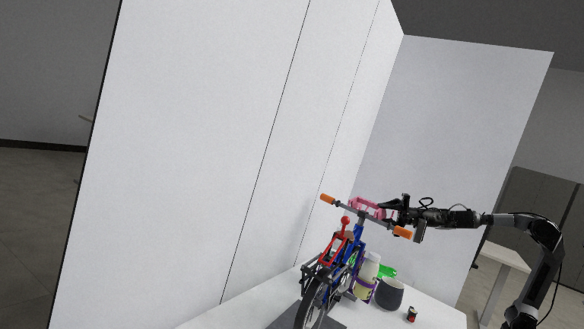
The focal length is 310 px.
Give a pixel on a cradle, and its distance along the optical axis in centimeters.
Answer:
(382, 212), 98.3 centimeters

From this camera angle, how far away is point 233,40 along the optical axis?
0.565 metres

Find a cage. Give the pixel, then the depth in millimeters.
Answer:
(366, 301), 974 millimeters

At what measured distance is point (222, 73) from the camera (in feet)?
1.865

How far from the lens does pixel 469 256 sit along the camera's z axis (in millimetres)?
1249

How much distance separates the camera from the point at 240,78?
0.612 metres

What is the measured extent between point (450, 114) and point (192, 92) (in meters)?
1.148

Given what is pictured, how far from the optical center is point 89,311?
1.617ft

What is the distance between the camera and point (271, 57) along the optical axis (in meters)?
0.672

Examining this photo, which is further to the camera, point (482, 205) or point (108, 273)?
point (482, 205)

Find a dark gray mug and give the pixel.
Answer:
[387,291]

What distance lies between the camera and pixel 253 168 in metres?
0.745

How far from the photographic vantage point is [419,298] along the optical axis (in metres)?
1.228

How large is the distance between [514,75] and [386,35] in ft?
1.707

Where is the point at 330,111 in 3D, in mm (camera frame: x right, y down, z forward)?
(125, -172, 1004)

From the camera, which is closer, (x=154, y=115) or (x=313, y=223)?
(x=154, y=115)

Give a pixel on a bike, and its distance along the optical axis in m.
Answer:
(303, 317), 0.691 m

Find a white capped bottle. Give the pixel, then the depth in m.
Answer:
[367, 275], 0.965 m

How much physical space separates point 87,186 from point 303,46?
555mm

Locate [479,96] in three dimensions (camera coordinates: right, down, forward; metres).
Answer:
(0.765, -0.278, 1.255)

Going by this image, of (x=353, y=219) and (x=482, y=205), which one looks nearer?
(x=482, y=205)

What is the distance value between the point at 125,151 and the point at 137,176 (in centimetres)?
4.8
